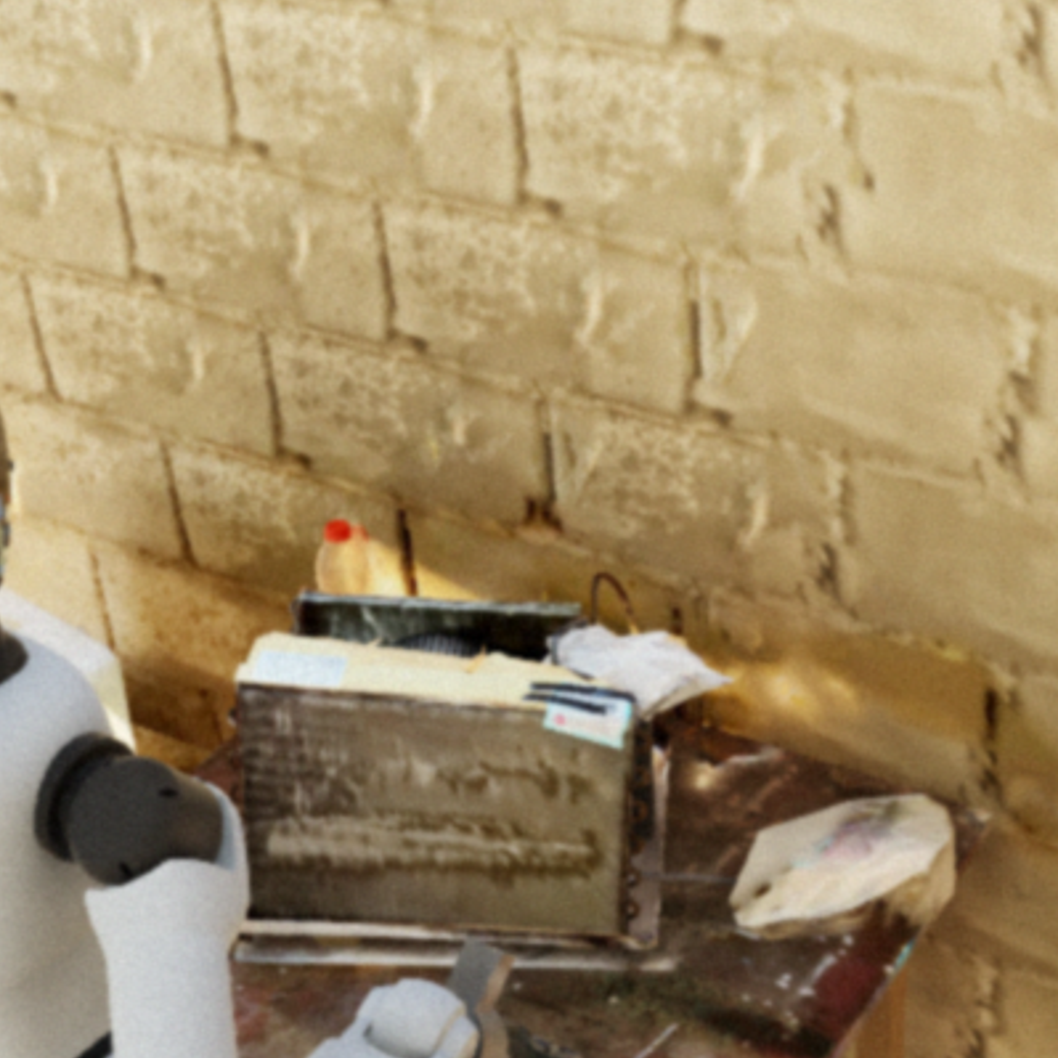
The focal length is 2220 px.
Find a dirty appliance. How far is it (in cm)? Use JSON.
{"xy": [353, 759], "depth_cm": 222.7}
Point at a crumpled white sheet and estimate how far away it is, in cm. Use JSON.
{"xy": [672, 680], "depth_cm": 220.5}
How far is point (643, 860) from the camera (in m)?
2.43
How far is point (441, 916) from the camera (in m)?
2.32
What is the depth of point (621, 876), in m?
2.27
